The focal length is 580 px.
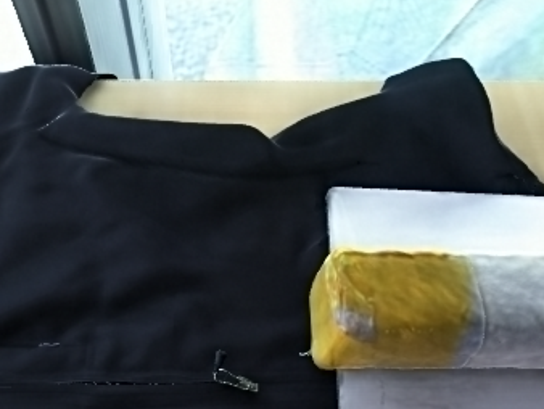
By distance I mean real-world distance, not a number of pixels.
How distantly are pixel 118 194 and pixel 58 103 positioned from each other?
0.118 meters

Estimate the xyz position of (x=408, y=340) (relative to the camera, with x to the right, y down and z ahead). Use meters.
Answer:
(0.073, 0.075, 0.322)

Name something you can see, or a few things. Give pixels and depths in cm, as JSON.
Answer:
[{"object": "long roll", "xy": [393, 287], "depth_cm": 32.8}]

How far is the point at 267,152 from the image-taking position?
42.5 centimetres

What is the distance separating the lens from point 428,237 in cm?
42.3

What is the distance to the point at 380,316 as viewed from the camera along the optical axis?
1.048ft

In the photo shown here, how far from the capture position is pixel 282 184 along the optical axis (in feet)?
1.428

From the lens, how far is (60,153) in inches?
17.24

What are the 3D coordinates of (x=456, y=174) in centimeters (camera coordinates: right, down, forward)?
(14.3, -2.3, 46.5)

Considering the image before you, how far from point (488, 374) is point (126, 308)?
0.234m

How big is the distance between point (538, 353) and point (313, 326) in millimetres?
128

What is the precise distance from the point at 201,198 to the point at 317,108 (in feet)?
0.518

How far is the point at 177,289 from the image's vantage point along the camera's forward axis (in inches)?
15.26

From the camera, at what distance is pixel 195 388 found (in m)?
0.353

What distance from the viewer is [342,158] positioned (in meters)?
0.447
